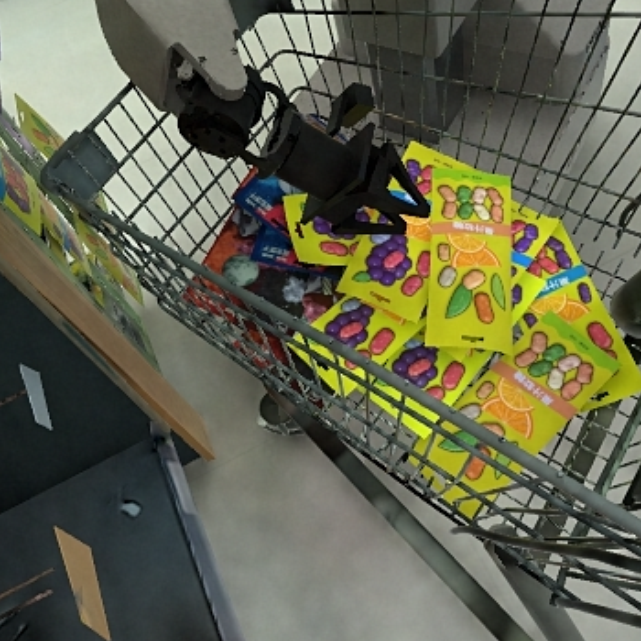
Out of the point at x=279, y=447 and the point at x=99, y=570, which one is the farther away? -> That's the point at x=279, y=447.
What distance is there between the point at x=284, y=532 and the point at x=519, y=77 (inches)? No need to be exact. -> The distance is about 34in.
If you measured straight from the point at x=464, y=178 to the point at x=99, y=570 with a ruler, what would you get (inches)? No need to be exact. -> About 29in.
I want to know how far the point at x=279, y=447 is from the point at x=347, y=632. (in inches) No need to be exact. -> My estimate is 13in.
At what distance from the camera does the point at x=284, y=532 appear (inches)? No need to be exact. -> Around 47in.
